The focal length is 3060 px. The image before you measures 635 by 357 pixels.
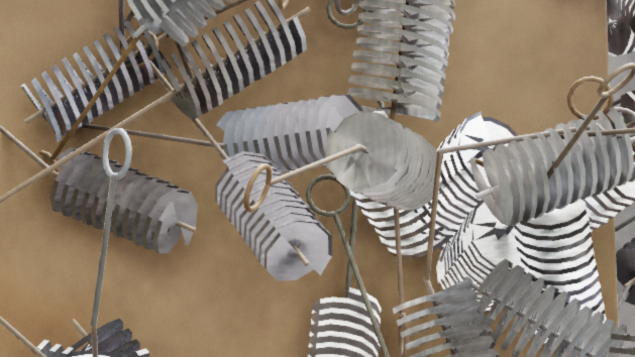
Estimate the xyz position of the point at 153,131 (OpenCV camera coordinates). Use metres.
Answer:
(-0.047, -0.013, 0.874)

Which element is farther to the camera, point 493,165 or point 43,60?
point 43,60

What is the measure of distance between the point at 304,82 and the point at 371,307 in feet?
0.286

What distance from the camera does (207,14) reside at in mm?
828

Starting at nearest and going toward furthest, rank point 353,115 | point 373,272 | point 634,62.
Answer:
point 353,115 < point 373,272 < point 634,62

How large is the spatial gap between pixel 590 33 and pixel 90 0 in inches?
5.80

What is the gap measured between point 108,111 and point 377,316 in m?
0.104

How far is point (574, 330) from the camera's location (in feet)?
2.657

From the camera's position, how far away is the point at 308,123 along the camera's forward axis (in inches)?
32.28

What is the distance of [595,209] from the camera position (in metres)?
0.836

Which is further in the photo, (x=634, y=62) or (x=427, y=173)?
(x=634, y=62)

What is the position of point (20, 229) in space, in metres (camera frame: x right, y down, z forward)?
(-0.083, 0.014, 0.856)

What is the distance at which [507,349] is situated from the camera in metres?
0.848

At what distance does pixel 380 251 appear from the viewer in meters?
0.861

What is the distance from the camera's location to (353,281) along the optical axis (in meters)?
0.855

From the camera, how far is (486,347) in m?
0.811

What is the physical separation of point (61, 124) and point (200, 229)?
0.162 feet

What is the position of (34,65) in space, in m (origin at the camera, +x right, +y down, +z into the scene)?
(-0.081, -0.033, 0.882)

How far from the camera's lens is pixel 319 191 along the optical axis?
86.9cm

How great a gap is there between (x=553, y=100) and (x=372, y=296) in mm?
95

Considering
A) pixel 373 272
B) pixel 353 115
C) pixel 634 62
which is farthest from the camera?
pixel 634 62

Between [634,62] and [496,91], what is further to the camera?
[634,62]

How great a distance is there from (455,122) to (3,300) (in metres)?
0.142
